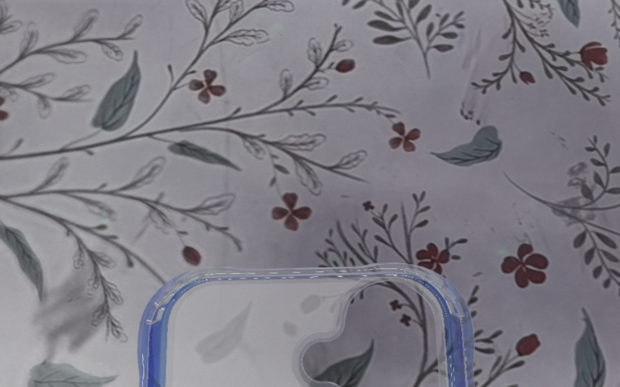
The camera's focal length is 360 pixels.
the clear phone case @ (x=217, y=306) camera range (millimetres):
91
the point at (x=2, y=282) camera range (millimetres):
139
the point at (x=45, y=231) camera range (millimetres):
141
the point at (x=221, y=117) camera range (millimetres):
147
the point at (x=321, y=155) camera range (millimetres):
146
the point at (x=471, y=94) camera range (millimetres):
149
